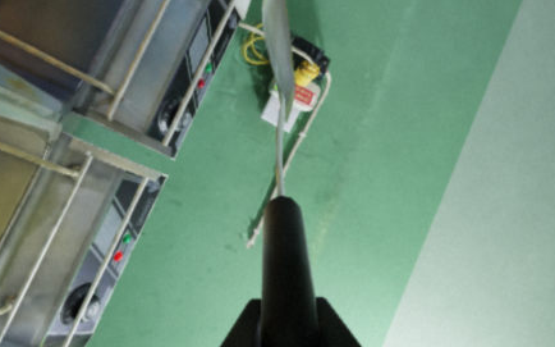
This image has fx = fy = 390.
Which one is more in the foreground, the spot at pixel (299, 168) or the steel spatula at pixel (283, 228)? the steel spatula at pixel (283, 228)
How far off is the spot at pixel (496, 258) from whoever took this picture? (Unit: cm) approximately 108.2 cm
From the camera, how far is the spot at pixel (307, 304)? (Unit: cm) approximately 9.2 cm
